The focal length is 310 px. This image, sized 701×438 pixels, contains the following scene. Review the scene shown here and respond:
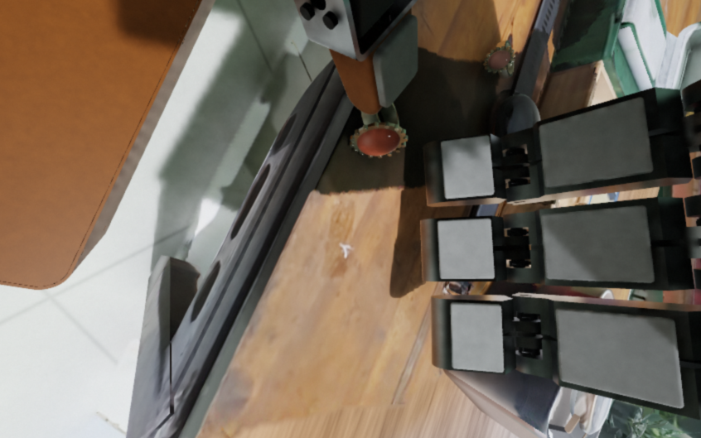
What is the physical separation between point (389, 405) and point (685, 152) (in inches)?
6.89

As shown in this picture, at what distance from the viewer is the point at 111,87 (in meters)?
0.176

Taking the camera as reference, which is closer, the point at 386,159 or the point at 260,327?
the point at 260,327

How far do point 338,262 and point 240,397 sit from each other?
0.218 ft

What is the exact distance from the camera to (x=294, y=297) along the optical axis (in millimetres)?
135

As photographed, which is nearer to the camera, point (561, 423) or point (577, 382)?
point (577, 382)

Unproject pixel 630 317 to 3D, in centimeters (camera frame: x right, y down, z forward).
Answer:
(9.2, 3.2, 9.3)

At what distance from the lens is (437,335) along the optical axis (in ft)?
0.417

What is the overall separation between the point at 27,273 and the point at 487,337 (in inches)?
8.74

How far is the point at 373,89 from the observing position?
10.9 centimetres

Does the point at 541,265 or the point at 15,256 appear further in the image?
the point at 15,256

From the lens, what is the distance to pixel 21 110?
0.528 ft

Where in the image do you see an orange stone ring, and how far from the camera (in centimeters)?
(370,136), 12.7 centimeters

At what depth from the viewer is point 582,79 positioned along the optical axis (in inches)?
7.83

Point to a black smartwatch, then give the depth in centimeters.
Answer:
(548, 4), 20.8 centimeters

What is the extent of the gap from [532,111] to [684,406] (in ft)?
0.559

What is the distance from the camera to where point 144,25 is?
180 millimetres

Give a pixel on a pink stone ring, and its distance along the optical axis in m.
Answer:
(504,51), 0.171 m

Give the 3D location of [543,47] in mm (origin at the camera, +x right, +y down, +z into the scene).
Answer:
(140, -123, 210)

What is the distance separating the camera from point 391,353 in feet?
0.551
